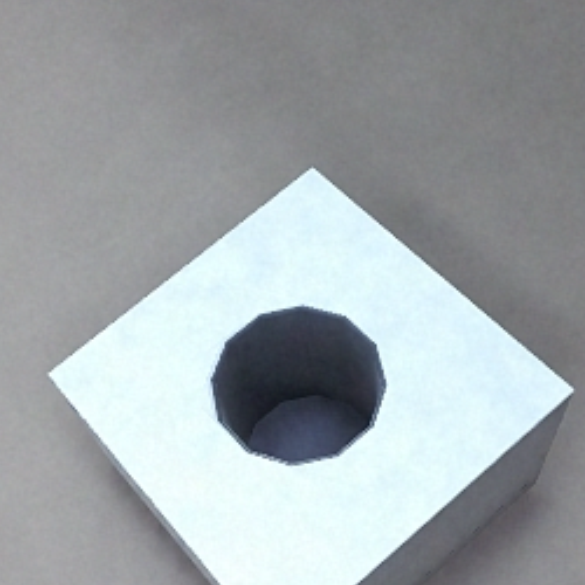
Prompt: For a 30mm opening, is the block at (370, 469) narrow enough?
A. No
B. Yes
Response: A.

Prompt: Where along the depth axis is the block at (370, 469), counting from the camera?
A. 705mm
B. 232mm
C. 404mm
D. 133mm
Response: D.

